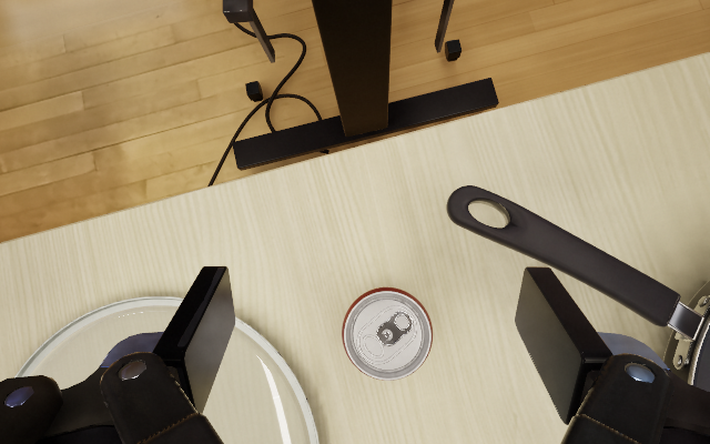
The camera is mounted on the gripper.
Compare the depth of the spot at pixel (665, 200) and the soda can at (394, 323). Which is farther?

the spot at pixel (665, 200)

What is the Euclidean distance between the spot at pixel (492, 433) and the black frying pan at (658, 298)?

163 millimetres

What's the distance from my viewpoint to the black frying pan at (658, 298)?

294 millimetres

